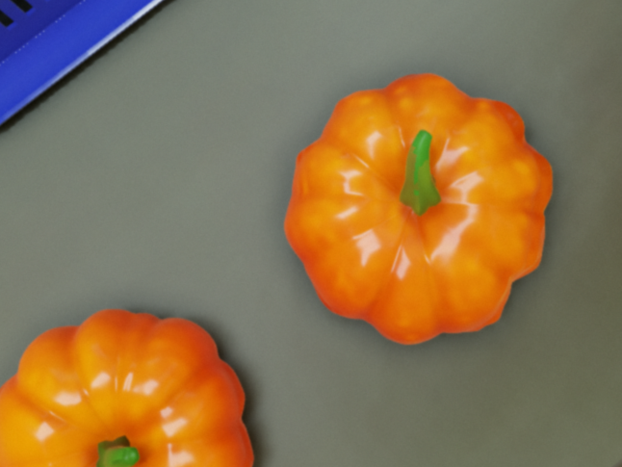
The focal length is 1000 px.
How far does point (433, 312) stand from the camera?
0.305 metres

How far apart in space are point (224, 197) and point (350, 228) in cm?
6.4

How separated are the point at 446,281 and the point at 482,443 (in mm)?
72

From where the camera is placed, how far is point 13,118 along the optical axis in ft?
1.154

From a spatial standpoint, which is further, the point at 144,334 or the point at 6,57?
the point at 6,57

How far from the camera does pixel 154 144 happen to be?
34.9 cm

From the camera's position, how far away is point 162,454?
29.5cm

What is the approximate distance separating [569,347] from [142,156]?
0.161 meters

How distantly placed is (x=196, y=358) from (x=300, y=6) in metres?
0.129

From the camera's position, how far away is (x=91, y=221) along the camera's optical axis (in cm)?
34.9

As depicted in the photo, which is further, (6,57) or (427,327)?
(6,57)

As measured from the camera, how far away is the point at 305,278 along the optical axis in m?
0.345

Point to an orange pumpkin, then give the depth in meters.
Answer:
[453,176], 0.300 meters

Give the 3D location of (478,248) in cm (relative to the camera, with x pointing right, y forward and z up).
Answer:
(5.0, 30.0, -0.5)

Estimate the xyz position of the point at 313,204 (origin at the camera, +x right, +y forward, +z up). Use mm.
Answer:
(1, 305, 9)

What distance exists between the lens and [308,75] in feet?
1.140

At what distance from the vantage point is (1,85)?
0.348 metres
